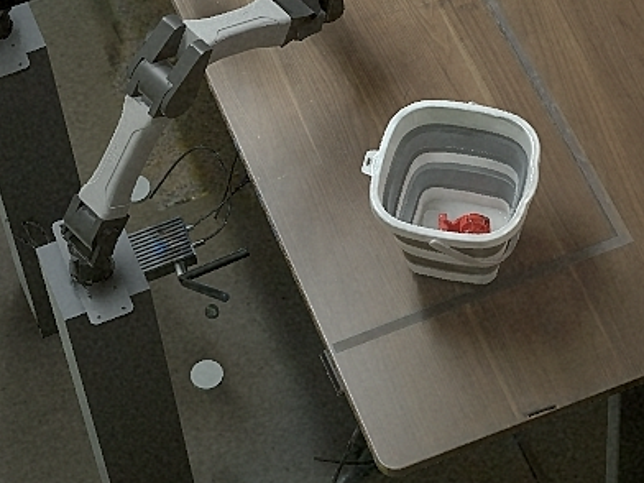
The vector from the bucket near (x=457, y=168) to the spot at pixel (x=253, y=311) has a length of 1.07 meters.
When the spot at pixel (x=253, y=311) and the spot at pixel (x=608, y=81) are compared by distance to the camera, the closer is the spot at pixel (x=608, y=81).
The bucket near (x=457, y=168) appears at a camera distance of 4.45 meters.
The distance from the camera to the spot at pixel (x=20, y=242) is 5.15 meters.
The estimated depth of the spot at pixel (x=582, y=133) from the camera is 4.56 meters.
